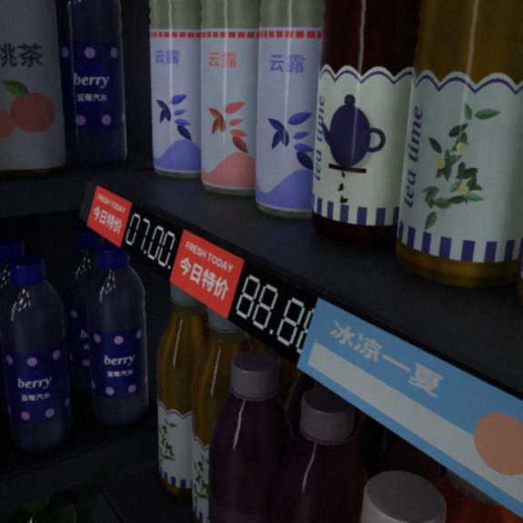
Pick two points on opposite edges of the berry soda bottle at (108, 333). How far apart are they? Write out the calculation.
Real size ≈ 6.4 cm
Opposite edges: (88, 335), (145, 332)
Size in pixels = sqrt((145 - 88)^2 + (335 - 332)^2) = 57 px
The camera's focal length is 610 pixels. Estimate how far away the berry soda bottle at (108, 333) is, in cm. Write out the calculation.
Depth = focal length * real size / size in pixels = 610 * 6.4 / 57 = 68.5 cm
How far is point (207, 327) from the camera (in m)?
0.525
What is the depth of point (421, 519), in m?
0.273
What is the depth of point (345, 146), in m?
0.314
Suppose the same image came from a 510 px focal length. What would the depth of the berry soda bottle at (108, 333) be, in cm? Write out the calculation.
Depth = focal length * real size / size in pixels = 510 * 6.4 / 57 = 57.3 cm
